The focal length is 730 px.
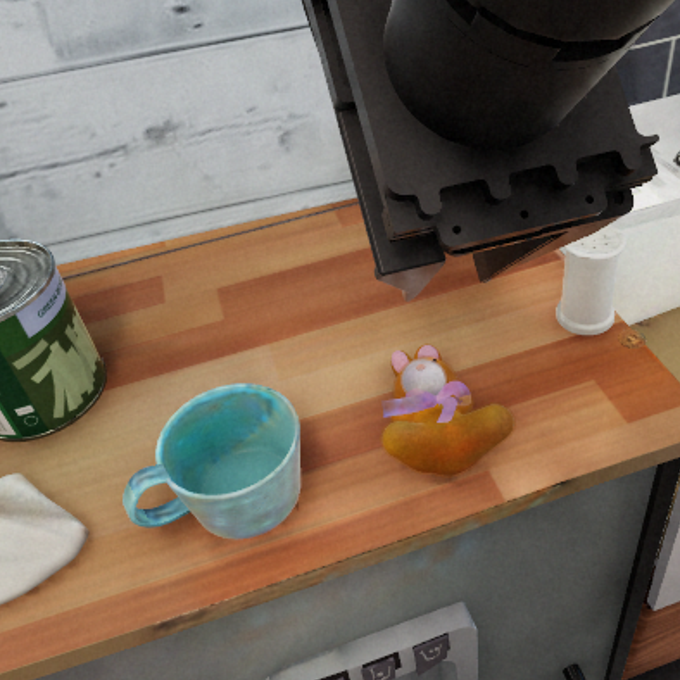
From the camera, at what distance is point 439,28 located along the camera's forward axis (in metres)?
0.153

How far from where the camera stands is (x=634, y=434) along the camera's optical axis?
1.057ft

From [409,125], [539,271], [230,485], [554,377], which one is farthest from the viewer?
[539,271]

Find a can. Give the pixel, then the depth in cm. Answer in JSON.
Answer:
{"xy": [6, 365], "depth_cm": 33.6}

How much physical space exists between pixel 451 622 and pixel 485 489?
0.108m

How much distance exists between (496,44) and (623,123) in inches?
2.83

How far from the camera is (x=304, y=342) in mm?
394

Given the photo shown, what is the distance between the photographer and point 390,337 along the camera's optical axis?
388 mm

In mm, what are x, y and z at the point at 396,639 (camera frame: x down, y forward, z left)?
(153, 381, -29)

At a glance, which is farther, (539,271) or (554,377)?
(539,271)

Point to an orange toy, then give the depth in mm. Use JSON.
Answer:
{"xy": [454, 440], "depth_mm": 304}

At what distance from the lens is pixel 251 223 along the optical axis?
0.486 m

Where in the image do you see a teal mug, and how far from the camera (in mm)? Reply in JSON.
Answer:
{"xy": [249, 440], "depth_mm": 338}

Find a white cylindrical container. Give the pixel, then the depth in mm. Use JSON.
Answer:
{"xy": [587, 295], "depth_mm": 353}

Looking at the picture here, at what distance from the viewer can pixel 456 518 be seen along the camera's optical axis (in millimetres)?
305

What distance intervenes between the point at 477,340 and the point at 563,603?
0.170 m

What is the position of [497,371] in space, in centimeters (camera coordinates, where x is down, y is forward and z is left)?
(1.6, 36.0, -7.9)

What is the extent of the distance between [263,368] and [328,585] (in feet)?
0.369

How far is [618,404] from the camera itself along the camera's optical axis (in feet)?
1.099

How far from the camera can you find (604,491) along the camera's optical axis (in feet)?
1.175

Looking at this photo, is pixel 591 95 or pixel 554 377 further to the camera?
pixel 554 377
